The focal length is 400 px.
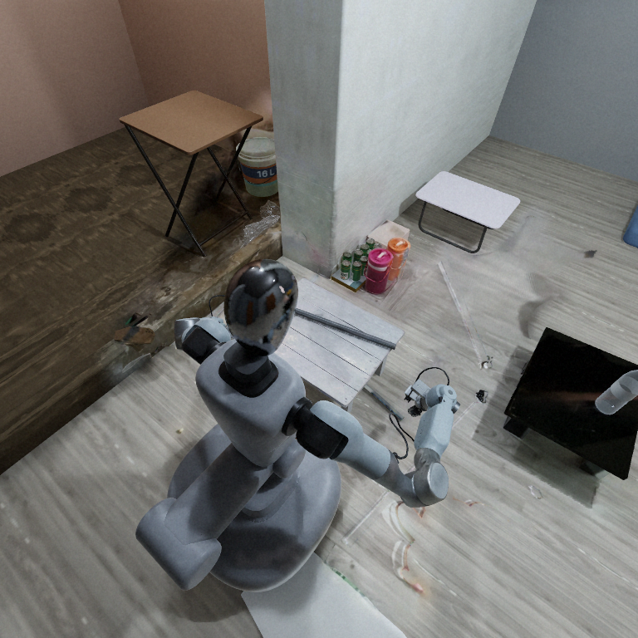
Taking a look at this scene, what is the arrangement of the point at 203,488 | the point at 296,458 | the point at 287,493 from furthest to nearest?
the point at 287,493
the point at 296,458
the point at 203,488

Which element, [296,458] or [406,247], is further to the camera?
[406,247]

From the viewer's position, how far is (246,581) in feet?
3.986

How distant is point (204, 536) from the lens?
1.083 metres

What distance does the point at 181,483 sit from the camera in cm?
137.5

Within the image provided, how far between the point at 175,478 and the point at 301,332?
76.2 cm

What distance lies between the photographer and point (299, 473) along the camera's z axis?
4.557 ft

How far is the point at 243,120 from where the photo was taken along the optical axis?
2137 mm

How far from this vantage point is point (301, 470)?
4.592ft

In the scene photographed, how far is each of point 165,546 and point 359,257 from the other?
173.7cm

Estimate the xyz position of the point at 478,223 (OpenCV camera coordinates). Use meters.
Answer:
(1.114, -0.666, 2.780)

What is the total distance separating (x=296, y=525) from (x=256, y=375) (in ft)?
2.196

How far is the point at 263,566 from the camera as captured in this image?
48.17 inches

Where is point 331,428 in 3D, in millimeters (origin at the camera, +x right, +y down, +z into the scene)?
(30, 257, 933)

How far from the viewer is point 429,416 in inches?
49.12

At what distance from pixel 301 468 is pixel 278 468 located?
8.34 inches

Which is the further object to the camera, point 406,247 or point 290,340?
point 406,247

